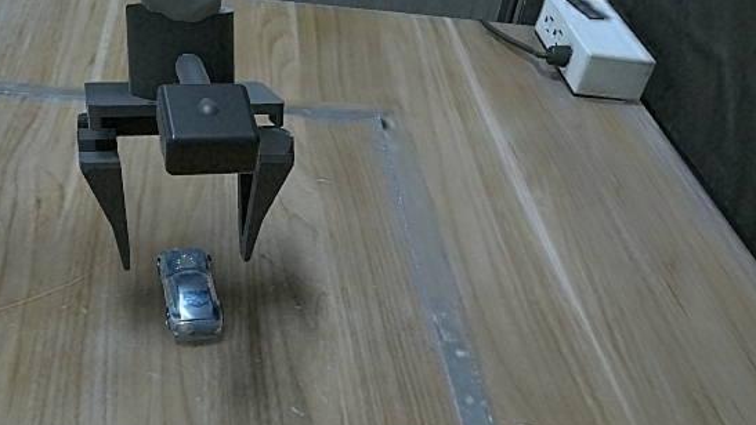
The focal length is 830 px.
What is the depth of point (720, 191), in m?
0.75
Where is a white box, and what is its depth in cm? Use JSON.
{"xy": [565, 26], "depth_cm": 83.0}
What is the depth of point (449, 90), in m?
0.78
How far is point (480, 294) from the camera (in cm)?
56.8
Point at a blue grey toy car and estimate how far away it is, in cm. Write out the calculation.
Pixel: (194, 267)
Edge pixels: (165, 298), (213, 289)
Size in the image = sqrt((213 - 165)**2 + (298 - 289)**2) = 49 px
Actual size ~ 2.9 cm
Distance = focal length * actual size / size in the image = 830 * 2.9 / 49 = 49.1 cm
